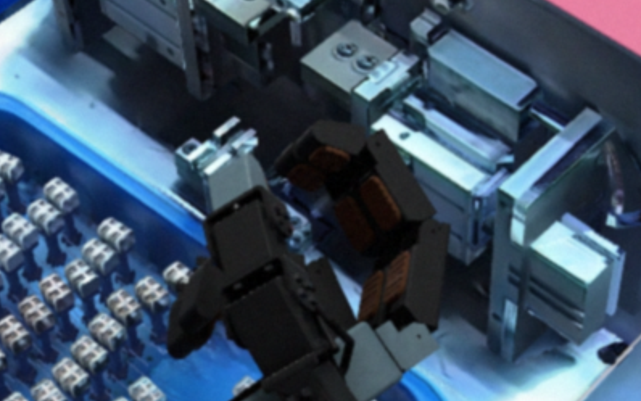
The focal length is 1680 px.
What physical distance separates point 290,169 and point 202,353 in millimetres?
208

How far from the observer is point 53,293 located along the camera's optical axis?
3.027ft

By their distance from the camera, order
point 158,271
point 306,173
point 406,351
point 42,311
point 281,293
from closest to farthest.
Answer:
1. point 281,293
2. point 406,351
3. point 306,173
4. point 42,311
5. point 158,271

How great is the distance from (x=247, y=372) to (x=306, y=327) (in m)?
0.294

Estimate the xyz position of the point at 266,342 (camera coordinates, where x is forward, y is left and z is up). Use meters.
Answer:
(0.654, 0.021, -0.055)

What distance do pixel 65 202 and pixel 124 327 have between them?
97 millimetres

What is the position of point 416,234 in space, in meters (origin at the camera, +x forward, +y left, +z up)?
(0.752, -0.043, -0.015)

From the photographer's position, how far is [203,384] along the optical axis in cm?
93.5

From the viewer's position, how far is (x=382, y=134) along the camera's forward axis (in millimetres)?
756

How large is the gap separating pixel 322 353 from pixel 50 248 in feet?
1.171

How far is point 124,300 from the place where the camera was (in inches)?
36.04

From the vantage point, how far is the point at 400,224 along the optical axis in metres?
0.750

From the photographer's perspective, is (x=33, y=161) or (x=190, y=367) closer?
(x=190, y=367)

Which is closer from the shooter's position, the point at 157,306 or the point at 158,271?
the point at 157,306

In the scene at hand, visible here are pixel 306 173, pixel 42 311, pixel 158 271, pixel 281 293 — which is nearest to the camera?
pixel 281 293

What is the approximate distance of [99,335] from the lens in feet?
2.966

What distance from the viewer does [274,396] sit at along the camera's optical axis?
0.673 m

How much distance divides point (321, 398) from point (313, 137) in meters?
0.144

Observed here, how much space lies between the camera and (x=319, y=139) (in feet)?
2.436

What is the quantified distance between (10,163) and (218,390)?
0.184 metres

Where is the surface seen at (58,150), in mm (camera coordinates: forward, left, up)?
(972, 151, 29)

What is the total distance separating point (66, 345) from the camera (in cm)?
95.5

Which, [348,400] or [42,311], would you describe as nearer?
[348,400]
